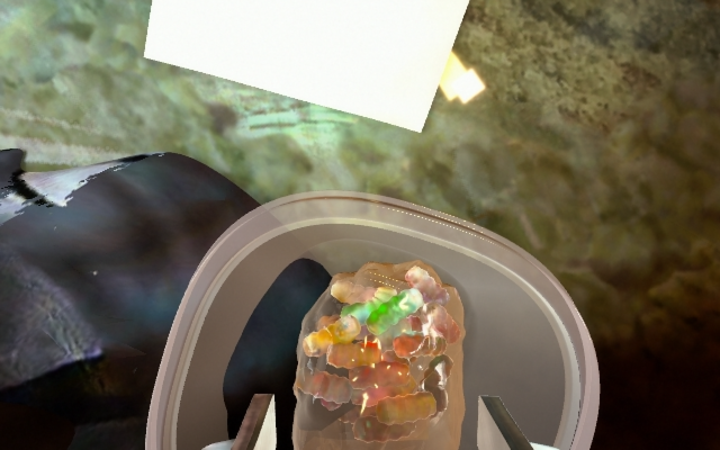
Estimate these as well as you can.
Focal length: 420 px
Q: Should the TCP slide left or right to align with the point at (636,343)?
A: Right
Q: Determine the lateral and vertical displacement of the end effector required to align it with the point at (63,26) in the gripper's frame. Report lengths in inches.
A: Left by 6.7 in and up by 6.9 in
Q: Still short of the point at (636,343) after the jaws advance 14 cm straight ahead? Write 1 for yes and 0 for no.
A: 0
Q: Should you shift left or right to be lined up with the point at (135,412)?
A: Left
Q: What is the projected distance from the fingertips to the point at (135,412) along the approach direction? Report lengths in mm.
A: Around 15 mm
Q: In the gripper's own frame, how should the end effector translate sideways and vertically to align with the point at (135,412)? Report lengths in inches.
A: Left by 4.2 in and down by 0.5 in
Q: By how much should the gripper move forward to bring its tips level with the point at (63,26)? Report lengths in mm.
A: Around 80 mm
